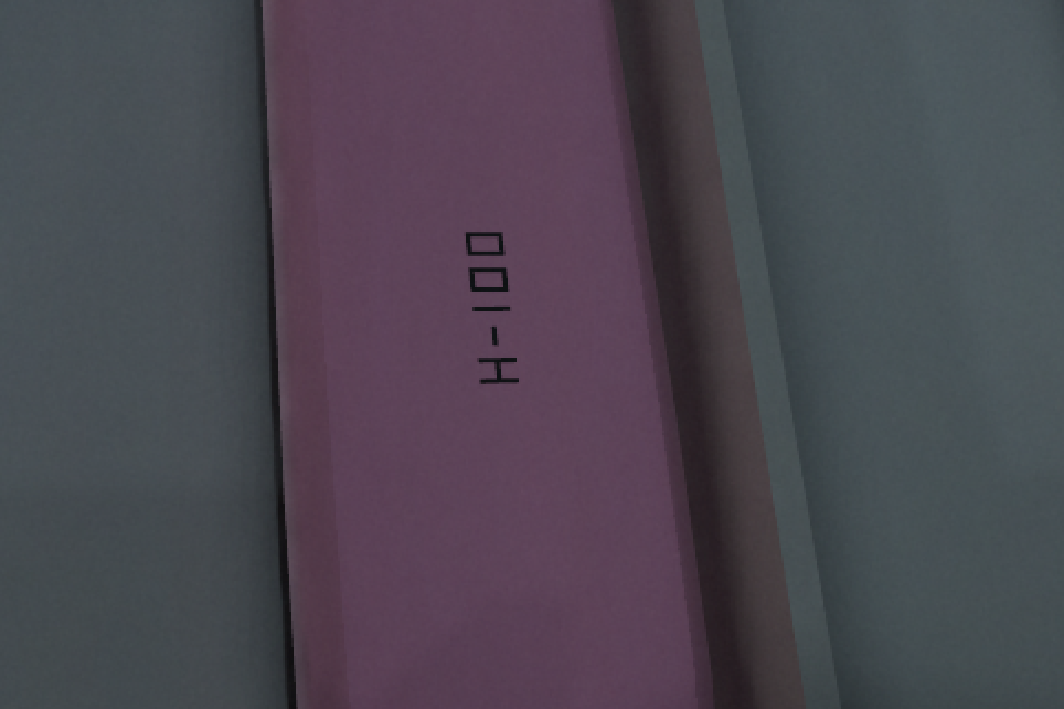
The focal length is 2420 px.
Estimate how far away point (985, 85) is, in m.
0.188
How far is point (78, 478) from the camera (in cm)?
15.0
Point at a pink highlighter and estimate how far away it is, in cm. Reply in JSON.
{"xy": [427, 500], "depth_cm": 13.7}
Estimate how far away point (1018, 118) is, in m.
0.187
